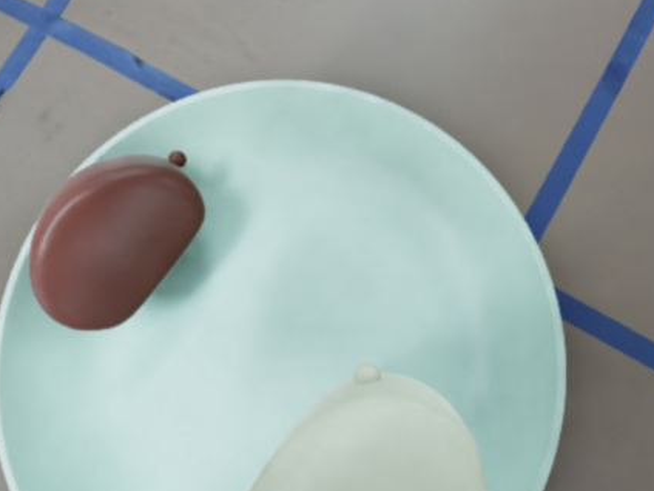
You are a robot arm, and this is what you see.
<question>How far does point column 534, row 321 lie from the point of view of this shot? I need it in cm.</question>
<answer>About 13.5 cm</answer>
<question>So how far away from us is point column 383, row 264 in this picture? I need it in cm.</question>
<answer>About 15.7 cm</answer>
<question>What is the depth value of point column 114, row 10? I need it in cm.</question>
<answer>About 19.2 cm</answer>
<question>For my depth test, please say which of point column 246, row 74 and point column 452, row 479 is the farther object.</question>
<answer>Point column 246, row 74</answer>
